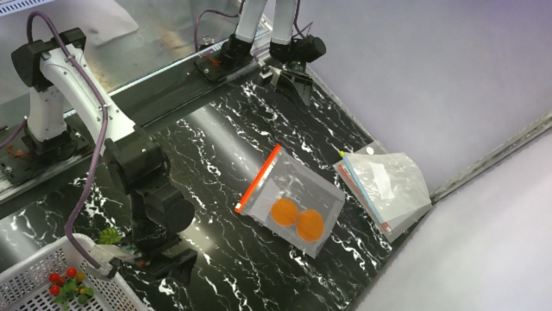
> Tell me the distance between the camera and the white plastic basket near (x=67, y=250). (Unit: metres) Answer in a sentence.
Relative to the camera, the white plastic basket near (x=67, y=250) sits at a depth of 0.97 m.
> Pixel (x=141, y=38): less than 0.8 m from camera?
No
> From the viewpoint of this shot, is pixel (x=285, y=241) under 0.6 m away?
No
> Depth estimate for the zip top bag near (x=382, y=188), please. (Unit: metres) Answer in a sentence.
The camera is separated from the zip top bag near (x=382, y=188) by 1.40 m.
> Who's farther from the camera here, pixel (x=361, y=239) or pixel (x=75, y=73)? Answer in a sentence.
Of pixel (x=361, y=239) and pixel (x=75, y=73), the more distant from the viewpoint is pixel (x=361, y=239).
